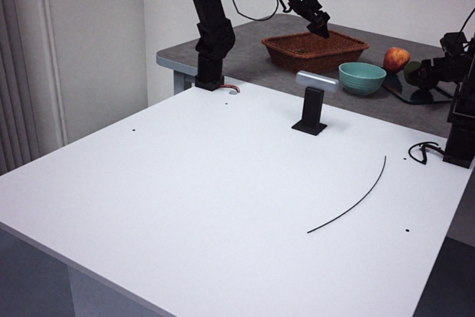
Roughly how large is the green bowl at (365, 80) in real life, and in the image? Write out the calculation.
Real size ≈ 11.0 cm
Edges: (340, 79), (384, 79)
Size in the image = 384 - 340 = 44 px
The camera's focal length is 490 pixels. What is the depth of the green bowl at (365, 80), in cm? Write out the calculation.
Distance from the camera = focal length * real size / size in the image = 490 * 11.0 / 44 = 122.5 cm
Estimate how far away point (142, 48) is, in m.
2.48
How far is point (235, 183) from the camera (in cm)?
84.8
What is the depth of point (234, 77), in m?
1.32
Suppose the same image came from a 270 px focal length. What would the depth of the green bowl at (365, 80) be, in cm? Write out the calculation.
Distance from the camera = focal length * real size / size in the image = 270 * 11.0 / 44 = 67.5 cm
